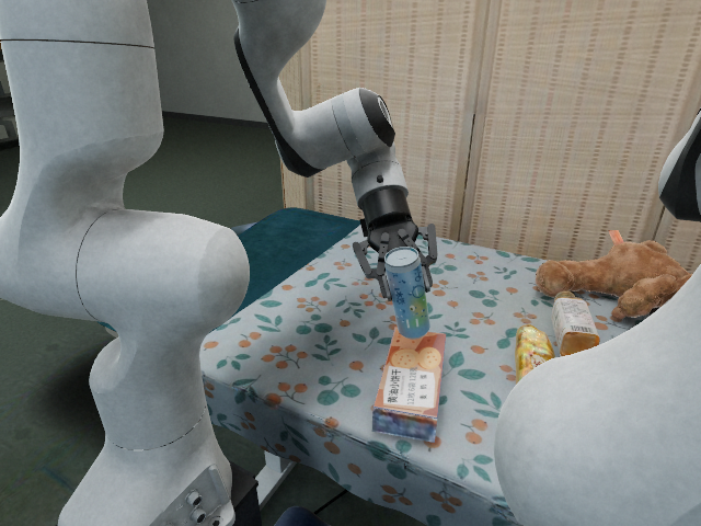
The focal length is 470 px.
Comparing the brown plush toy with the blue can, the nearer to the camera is the blue can.
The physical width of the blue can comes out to 2 in.
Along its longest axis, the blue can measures 6 in.
